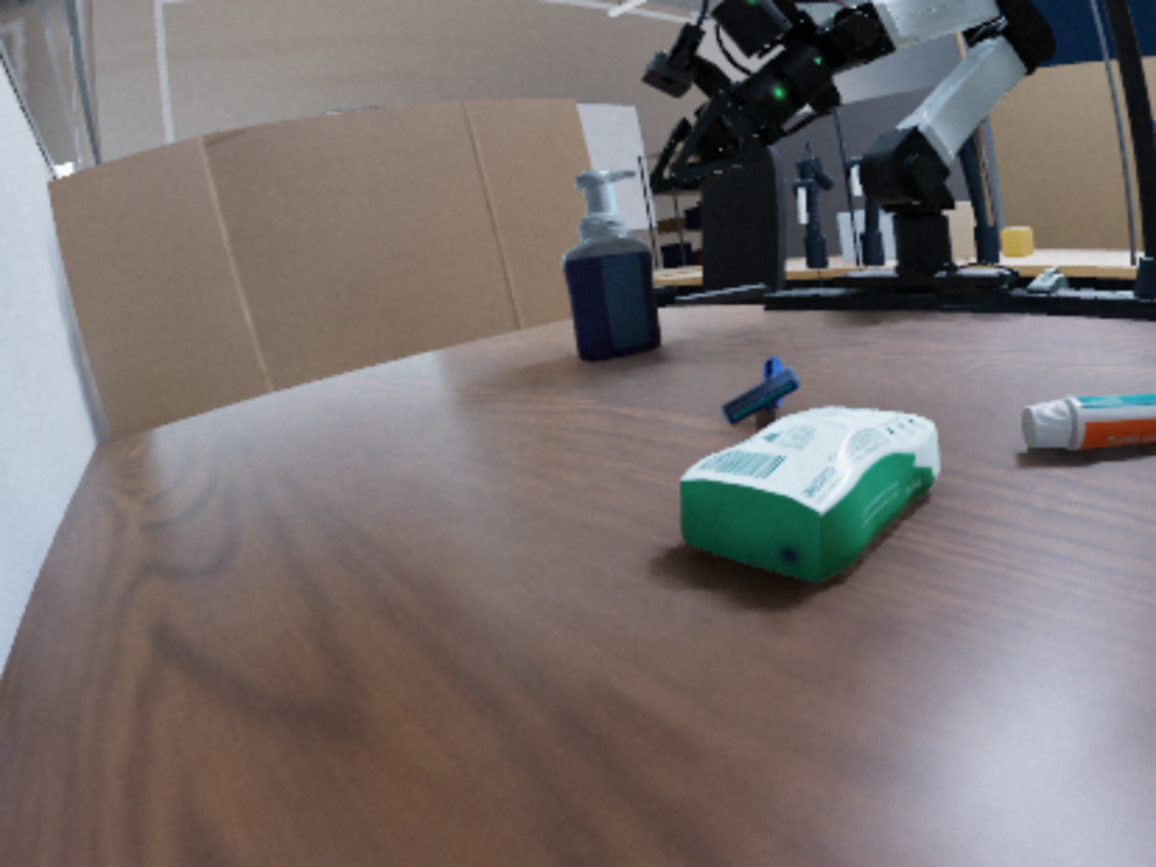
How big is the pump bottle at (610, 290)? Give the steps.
True size ≈ 10.7 cm
Opposite edges: (602, 237), (622, 357)
Size in the image = √((622 − 602)² + (357 − 237)²) = 122 px
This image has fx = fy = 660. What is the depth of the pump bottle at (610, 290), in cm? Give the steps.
Distance = focal length × true size / size in the image = 660 × 10.7 / 122 = 57.9 cm
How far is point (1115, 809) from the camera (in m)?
0.07
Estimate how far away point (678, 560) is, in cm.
19.7
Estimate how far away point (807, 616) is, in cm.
15.2
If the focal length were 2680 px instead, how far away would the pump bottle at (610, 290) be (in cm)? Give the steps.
Distance = focal length × true size / size in the image = 2680 × 10.7 / 122 = 235.0 cm
